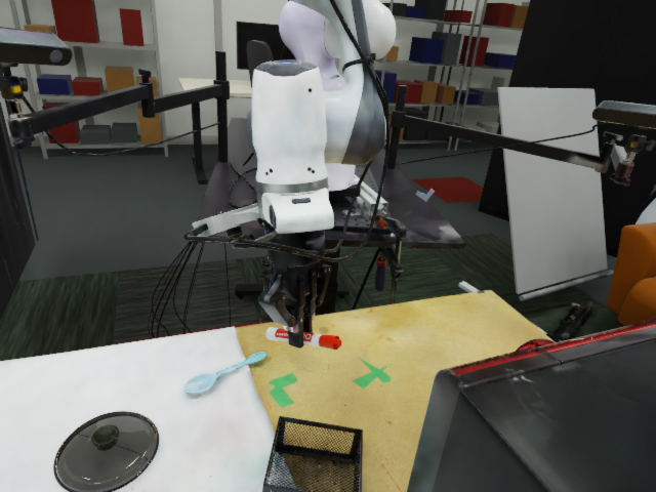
> depth from camera for the point at (295, 405)
0.673 m
> the camera and the pot lid located at (113, 458) more than 0.3 m apart? (yes/no)
yes
> Depth of the black mesh basket located at (298, 450) from the viewer?
0.595 m
> What's the z-distance of the point at (328, 454) from the camera?
0.594 m
> How much further away from here is the point at (211, 273) than the point at (297, 202)?
1.891 m
> Find the distance between the point at (357, 276) and the camera.
2.463 m
> Estimate depth: the point at (275, 260).
0.539 m
